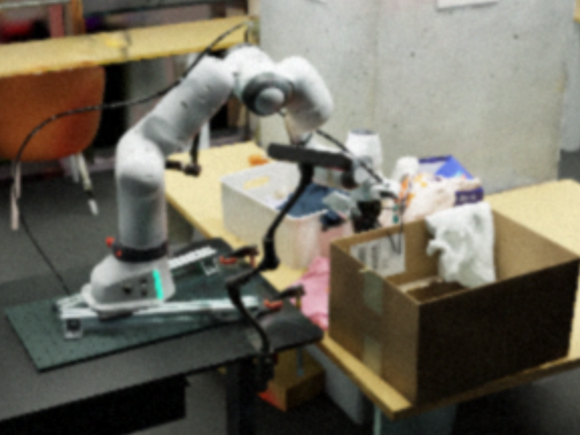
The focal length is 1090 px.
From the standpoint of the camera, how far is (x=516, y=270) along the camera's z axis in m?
2.749

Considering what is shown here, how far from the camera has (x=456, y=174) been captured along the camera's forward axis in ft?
10.237

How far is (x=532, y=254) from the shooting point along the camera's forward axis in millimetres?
2683

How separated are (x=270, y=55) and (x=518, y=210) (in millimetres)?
991

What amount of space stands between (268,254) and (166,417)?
0.557m

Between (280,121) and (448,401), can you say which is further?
(280,121)

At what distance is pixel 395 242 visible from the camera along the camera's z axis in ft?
8.858

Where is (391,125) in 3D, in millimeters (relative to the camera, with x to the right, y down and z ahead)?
(305, -275, 3272)

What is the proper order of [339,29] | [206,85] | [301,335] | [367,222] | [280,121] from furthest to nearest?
[280,121] → [339,29] → [367,222] → [301,335] → [206,85]

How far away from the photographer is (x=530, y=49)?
3.418m

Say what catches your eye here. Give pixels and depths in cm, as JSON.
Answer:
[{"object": "cardboard box", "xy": [403, 307], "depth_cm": 238.1}, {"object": "white rag", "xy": [470, 230], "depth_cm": 276.8}]

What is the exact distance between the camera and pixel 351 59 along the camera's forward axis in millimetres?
3251

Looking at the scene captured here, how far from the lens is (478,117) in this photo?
3419mm

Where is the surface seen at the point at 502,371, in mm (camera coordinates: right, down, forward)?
(489, 355, 2536)

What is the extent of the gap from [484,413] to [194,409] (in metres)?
0.987

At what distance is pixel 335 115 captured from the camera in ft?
11.172

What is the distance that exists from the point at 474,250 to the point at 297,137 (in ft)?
1.756

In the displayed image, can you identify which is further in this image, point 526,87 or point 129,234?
point 526,87
